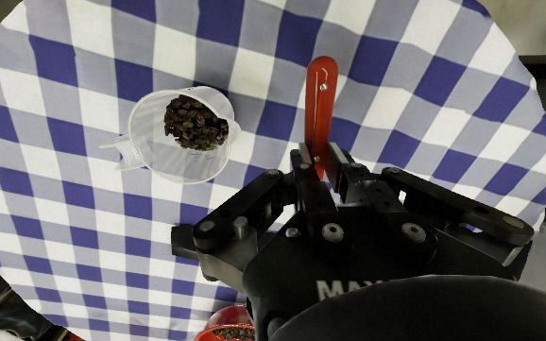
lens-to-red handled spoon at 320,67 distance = 0.131 metres
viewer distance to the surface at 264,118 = 0.264 metres
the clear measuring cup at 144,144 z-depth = 0.200 metres
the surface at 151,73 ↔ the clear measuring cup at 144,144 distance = 0.092 metres
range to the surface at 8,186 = 0.308 metres
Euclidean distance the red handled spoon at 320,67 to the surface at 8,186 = 0.441 metres
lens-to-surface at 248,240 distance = 0.088 metres
